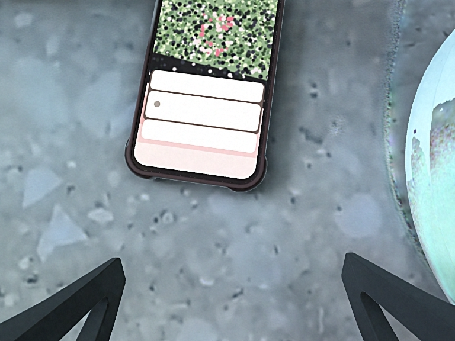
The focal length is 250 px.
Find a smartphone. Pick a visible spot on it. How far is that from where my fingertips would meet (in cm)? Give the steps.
Where the fingertips would meet: at (232, 266), depth: about 10.5 cm
Smartphone: at (207, 52), depth: about 15.0 cm
Ahead = object depth - fingertip depth = 15.0 - 10.5 = 4.5 cm
Right of the fingertips: about -1.5 cm
Down from the fingertips: about -11.3 cm
Distance = sqrt(ahead^2 + right^2 + down^2) = sqrt(4.5^2 + (-1.5)^2 + (-11.3)^2) = 12.3 cm
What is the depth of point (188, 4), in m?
0.154
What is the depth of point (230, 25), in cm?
15.1
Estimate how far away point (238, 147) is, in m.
0.143
